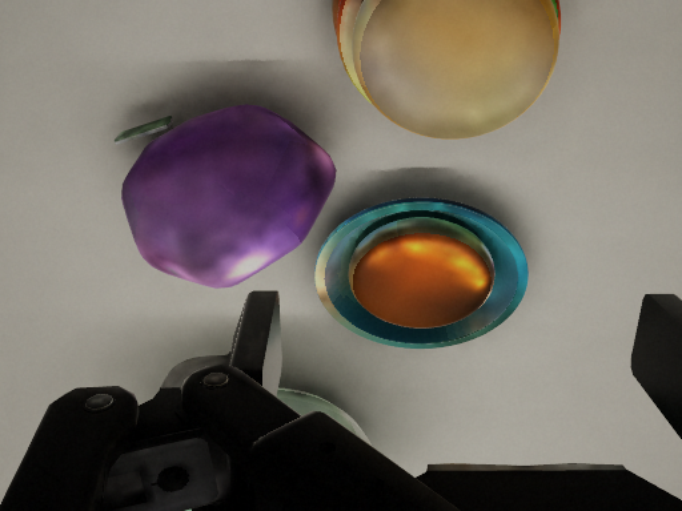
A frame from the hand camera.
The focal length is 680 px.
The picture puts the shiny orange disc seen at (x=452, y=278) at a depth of 311 mm.
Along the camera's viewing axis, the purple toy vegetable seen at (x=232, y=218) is 239 mm out.
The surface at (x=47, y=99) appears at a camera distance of 277 mm.
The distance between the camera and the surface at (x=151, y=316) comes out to 363 mm.
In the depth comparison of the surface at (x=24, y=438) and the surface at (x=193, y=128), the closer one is the surface at (x=193, y=128).
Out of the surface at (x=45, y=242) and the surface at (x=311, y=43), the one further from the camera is the surface at (x=45, y=242).
